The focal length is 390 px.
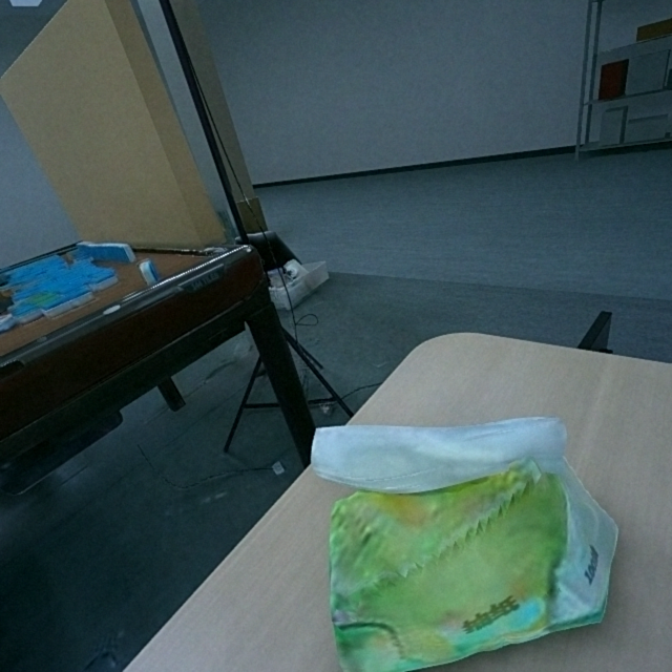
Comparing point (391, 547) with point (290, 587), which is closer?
point (391, 547)

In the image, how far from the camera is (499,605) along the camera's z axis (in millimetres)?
164

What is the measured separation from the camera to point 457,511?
17.0 centimetres

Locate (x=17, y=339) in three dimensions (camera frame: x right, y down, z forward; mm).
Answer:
(-540, 6, 656)

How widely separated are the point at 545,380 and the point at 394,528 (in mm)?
236

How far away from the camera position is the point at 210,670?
208mm

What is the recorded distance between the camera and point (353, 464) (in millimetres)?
198

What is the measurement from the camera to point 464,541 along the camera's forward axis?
0.529 feet

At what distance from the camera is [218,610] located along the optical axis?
0.234 m

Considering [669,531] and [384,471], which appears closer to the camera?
[384,471]

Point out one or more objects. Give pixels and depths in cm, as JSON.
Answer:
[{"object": "green tissue pack", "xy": [525, 546], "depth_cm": 16.5}]

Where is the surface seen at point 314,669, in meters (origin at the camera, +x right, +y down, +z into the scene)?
(-0.011, 0.171, 0.198)

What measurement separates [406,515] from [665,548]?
155 millimetres

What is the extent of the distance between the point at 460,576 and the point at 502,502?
0.116 feet

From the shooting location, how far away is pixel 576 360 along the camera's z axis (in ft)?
1.166

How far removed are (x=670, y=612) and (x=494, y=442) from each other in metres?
0.122

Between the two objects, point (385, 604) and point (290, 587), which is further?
point (290, 587)

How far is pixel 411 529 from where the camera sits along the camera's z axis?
0.172 metres
